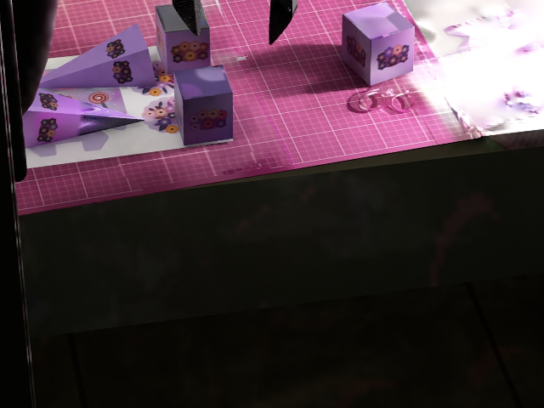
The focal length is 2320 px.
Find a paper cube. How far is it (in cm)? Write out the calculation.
Location: (374, 60)
Edge pixels: (367, 6), (389, 79)
Size in the image = √((389 − 367)² + (79 − 6)²) = 76 px
Physical size ≈ 9.1 cm
Distance = focal length × physical size ÷ size in the image = 2320 × 9.1 ÷ 76 = 277.8 cm
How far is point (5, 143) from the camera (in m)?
1.986
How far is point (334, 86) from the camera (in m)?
2.743
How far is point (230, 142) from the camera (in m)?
2.658
